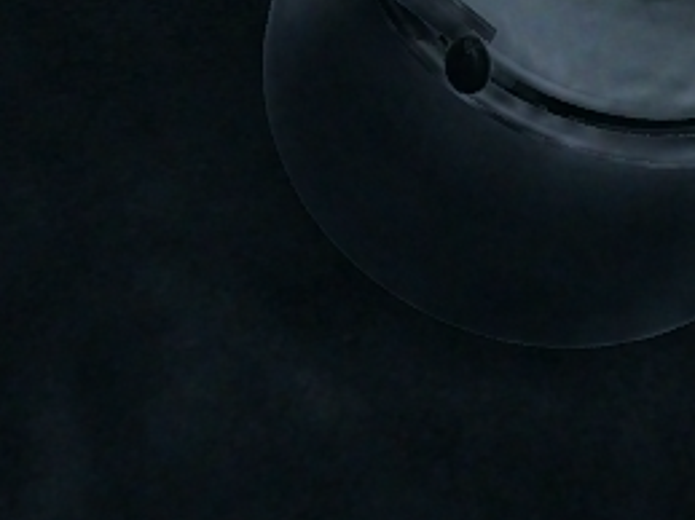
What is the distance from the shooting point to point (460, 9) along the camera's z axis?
0.08 metres

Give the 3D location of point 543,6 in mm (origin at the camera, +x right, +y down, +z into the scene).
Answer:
(26, -34, 85)

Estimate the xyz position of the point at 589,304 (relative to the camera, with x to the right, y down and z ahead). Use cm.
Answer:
(3.7, 0.7, 10.0)

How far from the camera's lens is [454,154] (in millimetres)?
88

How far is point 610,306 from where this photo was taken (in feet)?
0.33

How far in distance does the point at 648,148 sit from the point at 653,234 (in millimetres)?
14

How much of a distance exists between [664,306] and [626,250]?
1.8 centimetres

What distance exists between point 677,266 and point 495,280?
0.03m

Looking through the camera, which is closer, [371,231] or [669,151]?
[669,151]

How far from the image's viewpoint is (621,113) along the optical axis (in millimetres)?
82

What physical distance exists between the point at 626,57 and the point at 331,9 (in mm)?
42

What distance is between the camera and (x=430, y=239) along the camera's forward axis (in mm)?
99

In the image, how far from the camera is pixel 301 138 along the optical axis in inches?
4.29

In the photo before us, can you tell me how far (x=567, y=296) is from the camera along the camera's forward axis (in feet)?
0.32

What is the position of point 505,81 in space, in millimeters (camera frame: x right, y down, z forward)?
(21, -24, 85)

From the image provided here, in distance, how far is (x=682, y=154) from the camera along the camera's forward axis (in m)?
0.08

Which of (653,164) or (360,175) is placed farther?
(360,175)

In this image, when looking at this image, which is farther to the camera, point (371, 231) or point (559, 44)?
point (371, 231)

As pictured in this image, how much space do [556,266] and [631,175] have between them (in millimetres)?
18

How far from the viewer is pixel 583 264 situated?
0.306 ft

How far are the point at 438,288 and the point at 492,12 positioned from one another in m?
0.04
